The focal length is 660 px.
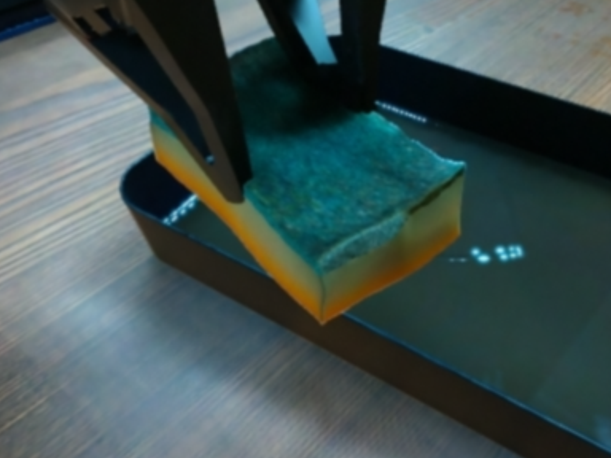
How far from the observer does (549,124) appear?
0.348 meters

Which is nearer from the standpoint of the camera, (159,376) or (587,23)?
(159,376)

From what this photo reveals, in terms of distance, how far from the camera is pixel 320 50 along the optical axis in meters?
0.217

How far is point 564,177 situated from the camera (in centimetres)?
34.8

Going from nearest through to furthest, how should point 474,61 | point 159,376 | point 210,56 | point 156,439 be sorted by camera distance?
point 210,56 < point 156,439 < point 159,376 < point 474,61

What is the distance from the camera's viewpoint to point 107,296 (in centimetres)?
32.3

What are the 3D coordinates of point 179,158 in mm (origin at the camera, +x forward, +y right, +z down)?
(217, -41, -23)

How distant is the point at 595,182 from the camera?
343mm

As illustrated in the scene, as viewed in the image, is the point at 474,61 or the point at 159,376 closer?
the point at 159,376

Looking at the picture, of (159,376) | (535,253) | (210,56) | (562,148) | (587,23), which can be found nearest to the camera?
(210,56)

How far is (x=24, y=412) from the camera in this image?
28.2 cm

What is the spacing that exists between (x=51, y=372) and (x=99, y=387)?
23mm

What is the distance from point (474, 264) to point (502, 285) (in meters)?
0.017

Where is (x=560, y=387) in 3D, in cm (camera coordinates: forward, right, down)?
(25.9, 10.2, 6.3)

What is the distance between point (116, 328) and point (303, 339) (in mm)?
84

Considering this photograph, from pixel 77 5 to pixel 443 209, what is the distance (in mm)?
114

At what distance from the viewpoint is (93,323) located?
0.312 metres

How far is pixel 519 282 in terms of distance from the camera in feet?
0.978

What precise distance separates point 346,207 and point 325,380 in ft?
0.399

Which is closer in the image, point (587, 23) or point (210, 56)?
point (210, 56)

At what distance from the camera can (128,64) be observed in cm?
19.2

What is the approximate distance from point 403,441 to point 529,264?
105 millimetres

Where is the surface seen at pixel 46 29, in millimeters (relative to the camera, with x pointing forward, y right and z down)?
(524, -200, -156)
